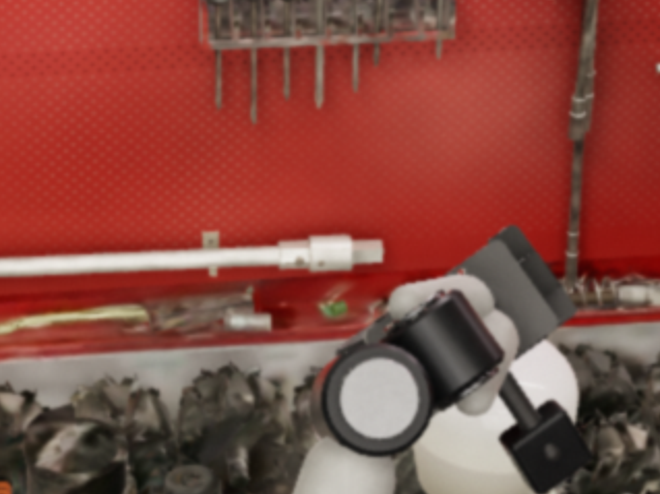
Work out how far the spot at (574,402) is from the camera's viewpoint. Report lengths in metres. Answer in JSON. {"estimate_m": 2.87}
Say how far the spot at (42,137) is from the spot at (276,488). Report lengths in metres. Answer in JSON. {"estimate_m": 0.35}
depth from camera for the spot at (565,232)
Report lengths in metres. Answer in JSON. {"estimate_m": 3.03}
In the actual world, the spot at (483,34) is how far from the spot at (565,232)? Report lengths in metres. Answer in JSON. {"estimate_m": 0.20}
Estimate depth: the spot at (243,27). Report lengths in metres. Answer in JSON. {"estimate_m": 2.88}
I'm checking: the spot at (617,147) further than 1.4 m from the camera? Answer in JSON. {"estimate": true}
What distance separates the spot at (483,34) from the camera? Report lengths in metres. Answer in JSON. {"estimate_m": 2.92}
